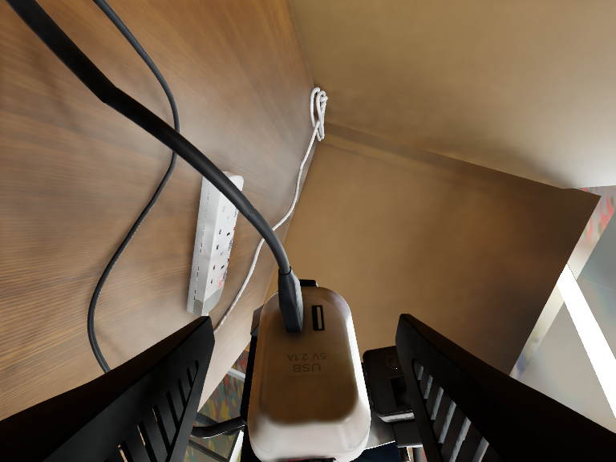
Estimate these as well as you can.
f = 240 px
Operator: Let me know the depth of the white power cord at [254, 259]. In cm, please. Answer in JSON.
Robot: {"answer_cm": 53.5}
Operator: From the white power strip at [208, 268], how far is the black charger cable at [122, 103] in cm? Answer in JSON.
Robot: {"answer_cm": 28.4}
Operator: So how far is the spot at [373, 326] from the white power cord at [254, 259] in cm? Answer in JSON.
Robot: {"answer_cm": 49.6}
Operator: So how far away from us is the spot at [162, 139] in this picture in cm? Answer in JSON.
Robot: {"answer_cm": 4.8}
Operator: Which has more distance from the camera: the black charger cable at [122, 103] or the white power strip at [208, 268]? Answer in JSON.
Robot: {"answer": "white power strip"}
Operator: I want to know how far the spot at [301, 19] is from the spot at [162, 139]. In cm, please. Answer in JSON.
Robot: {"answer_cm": 40.7}
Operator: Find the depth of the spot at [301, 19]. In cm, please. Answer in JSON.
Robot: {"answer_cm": 33.8}
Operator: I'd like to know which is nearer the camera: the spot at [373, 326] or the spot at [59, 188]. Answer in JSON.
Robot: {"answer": "spot at [59, 188]"}
